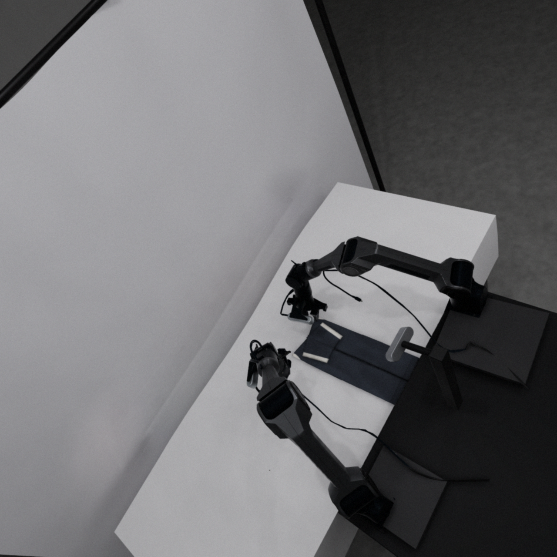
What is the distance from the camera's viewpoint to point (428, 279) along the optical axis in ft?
3.925

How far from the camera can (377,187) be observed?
2846mm

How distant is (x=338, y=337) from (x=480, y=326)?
0.476 metres

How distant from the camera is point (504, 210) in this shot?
239.2cm

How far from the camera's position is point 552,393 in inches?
43.35

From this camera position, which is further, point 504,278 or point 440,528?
point 504,278

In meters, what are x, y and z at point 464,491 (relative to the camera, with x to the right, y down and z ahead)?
(0.447, 0.511, 1.069)

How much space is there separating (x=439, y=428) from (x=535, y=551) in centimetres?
31.1

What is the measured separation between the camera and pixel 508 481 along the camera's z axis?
104.4 cm

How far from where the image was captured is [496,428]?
1111mm

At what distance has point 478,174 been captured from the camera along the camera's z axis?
8.472 ft

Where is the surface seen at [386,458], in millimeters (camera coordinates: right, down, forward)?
(279, 467, 1156)

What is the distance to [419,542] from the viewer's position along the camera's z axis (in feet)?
3.426

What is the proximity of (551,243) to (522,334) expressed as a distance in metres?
1.283

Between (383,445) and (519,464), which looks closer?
(519,464)

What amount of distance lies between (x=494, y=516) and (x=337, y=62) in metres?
1.718

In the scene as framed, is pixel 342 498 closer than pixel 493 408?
Yes

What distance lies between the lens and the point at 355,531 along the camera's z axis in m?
1.441

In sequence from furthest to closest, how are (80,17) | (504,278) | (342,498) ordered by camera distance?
(504,278)
(80,17)
(342,498)

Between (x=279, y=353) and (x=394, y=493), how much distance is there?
471mm

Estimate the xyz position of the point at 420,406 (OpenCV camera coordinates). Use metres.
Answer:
(0.386, 0.347, 1.212)

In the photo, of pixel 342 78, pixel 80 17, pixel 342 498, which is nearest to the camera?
pixel 342 498

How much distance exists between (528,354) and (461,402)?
0.675 ft
